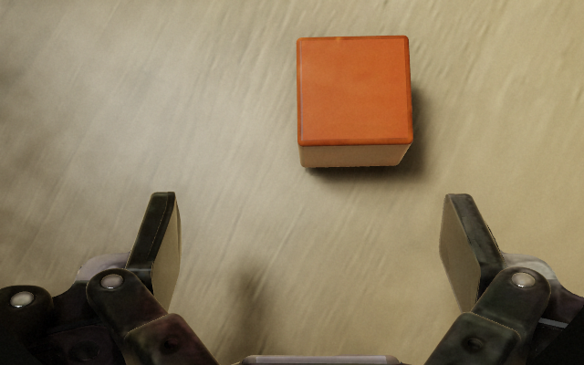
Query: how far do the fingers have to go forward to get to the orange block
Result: 38 mm
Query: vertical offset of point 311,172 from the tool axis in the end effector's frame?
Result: down: 21 mm
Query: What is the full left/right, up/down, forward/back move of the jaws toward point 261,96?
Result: left: 18 mm; up: 3 mm; forward: 77 mm
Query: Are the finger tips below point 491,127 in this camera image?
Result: yes
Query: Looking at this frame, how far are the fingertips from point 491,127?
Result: 99 mm
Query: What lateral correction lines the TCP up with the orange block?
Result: right: 15 mm
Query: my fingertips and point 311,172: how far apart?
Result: 60 mm
